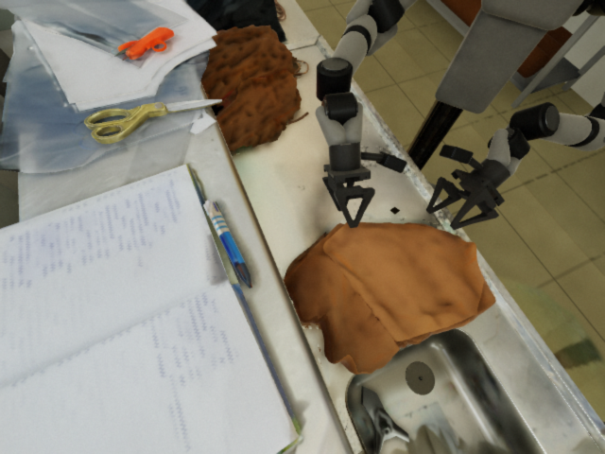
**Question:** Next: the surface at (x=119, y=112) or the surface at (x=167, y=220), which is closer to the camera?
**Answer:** the surface at (x=167, y=220)

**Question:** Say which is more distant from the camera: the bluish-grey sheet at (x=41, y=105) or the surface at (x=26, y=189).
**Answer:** the bluish-grey sheet at (x=41, y=105)

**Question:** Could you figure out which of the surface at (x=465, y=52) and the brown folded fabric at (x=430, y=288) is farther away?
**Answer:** the surface at (x=465, y=52)

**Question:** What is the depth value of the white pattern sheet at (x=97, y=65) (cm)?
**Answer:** 53.2 cm

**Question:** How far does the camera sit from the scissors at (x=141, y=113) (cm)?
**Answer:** 47.3 cm

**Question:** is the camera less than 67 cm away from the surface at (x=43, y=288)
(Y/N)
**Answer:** Y

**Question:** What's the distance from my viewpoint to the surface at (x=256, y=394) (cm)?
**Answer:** 31.6 cm

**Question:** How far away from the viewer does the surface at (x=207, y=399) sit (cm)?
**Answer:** 31.2 cm

